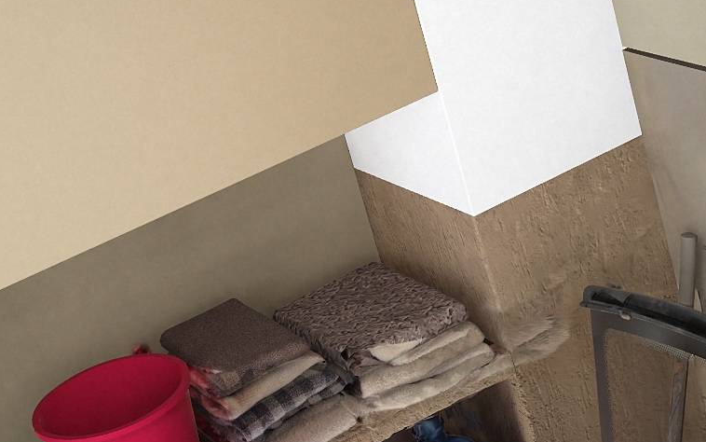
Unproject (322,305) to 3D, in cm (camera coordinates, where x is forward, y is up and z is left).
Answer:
(278.8, -11.8, 4.3)

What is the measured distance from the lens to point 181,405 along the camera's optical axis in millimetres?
2496

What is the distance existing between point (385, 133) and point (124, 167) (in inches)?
19.85

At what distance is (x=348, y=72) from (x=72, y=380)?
0.545 meters

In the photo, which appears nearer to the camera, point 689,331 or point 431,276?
point 689,331

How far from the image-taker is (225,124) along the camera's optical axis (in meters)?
2.449

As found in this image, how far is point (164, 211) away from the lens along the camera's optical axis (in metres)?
2.438

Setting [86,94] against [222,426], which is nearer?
[86,94]

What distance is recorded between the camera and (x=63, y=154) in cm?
236.0

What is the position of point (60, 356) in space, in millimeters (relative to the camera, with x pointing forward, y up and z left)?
(2779, -190, 410)

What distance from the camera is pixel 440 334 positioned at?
2.680 metres

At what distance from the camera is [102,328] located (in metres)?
2.799

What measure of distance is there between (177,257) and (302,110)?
0.427 metres

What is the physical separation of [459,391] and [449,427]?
0.343 m

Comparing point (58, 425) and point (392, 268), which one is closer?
point (58, 425)

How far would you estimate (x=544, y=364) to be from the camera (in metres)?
2.763

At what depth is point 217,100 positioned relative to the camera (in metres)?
2.436
